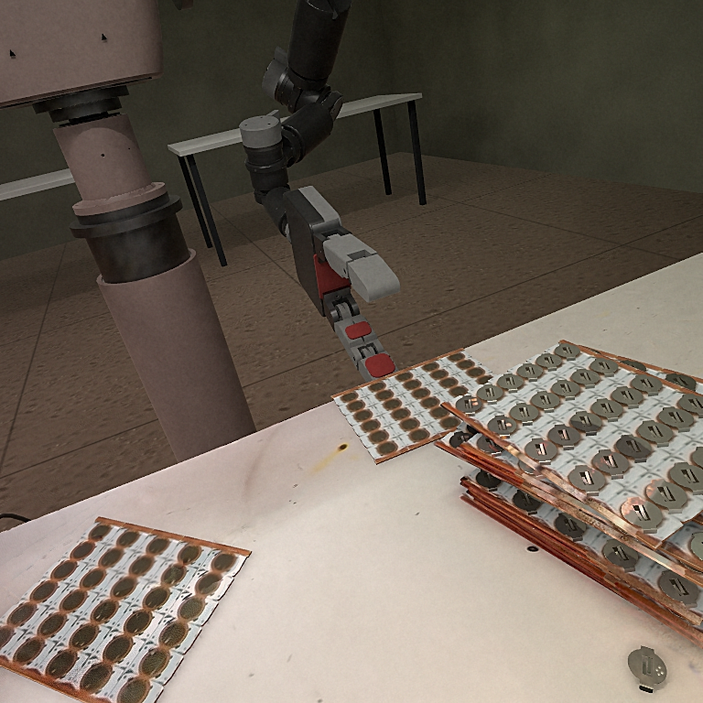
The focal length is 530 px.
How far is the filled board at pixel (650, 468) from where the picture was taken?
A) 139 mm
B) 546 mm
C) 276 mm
C) 276 mm
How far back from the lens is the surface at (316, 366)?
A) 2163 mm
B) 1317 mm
A) 2163 mm
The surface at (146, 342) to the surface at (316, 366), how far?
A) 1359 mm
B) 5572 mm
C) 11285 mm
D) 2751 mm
A) 1359 mm
